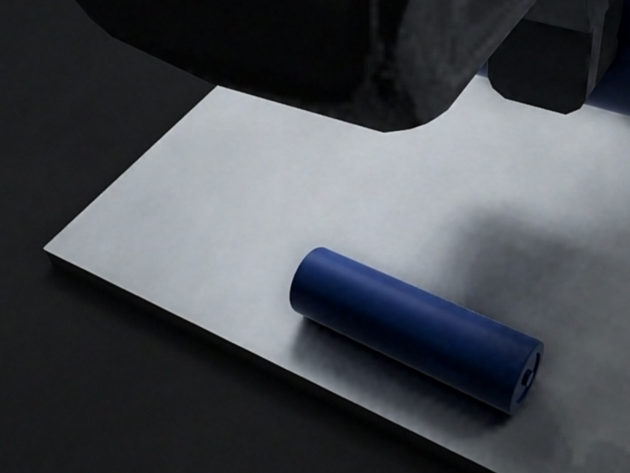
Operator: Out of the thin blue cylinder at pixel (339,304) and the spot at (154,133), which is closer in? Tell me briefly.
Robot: The thin blue cylinder at pixel (339,304), I think.
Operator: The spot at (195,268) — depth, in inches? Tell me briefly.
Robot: Around 7.7 inches.
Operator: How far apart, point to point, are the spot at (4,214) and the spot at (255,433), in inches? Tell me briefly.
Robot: Somewhere around 3.9 inches.
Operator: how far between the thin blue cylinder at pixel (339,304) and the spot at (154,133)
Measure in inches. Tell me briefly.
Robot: Just about 3.9 inches.
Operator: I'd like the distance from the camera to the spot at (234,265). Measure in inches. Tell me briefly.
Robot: Roughly 7.6 inches from the viewpoint.
